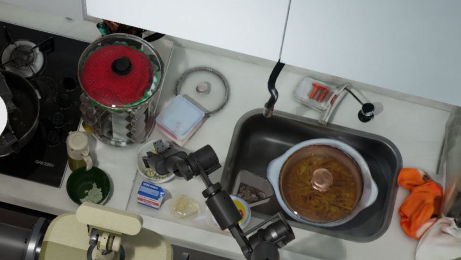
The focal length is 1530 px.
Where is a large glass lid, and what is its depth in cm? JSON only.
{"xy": [103, 64], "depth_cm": 423.0}
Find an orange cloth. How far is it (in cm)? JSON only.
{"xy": [425, 196], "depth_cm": 446.6}
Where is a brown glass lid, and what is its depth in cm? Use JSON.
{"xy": [322, 198], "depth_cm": 449.3}
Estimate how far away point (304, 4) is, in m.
3.424
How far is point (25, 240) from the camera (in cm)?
373.6
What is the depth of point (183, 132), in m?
4.434
